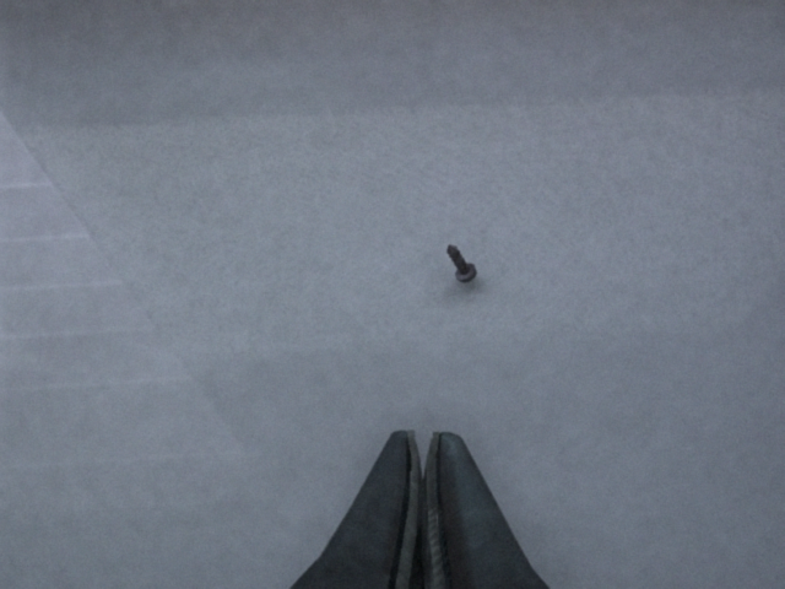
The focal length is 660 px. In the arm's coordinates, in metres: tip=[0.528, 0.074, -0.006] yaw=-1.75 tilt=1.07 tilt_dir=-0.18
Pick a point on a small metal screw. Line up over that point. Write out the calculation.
Small metal screw: at (465, 270)
Spot straight below the gripper: (418, 499)
Gap right in the image ≈ 0.009 m
Gap up in the image ≈ 0.044 m
Image right, in the arm's axes = (cos(yaw), sin(yaw)) = (cos(-1.75), sin(-1.75)) = (-0.178, -0.984)
Image up, in the arm's axes = (-sin(yaw), cos(yaw)) = (0.984, -0.178)
Move = gap right · image right + gap up · image up = 0.009 · (-0.178, -0.984) + 0.044 · (0.984, -0.178) = (0.042, -0.017) m
Target = tip + move = (0.528, 0.074) + (0.042, -0.017) = (0.570, 0.057) m
Distance to move = √(0.042² + (-0.017)²) = 0.045 m
Lined up already (within 0.02 m)? 0.045 ≥ 0.02, so no
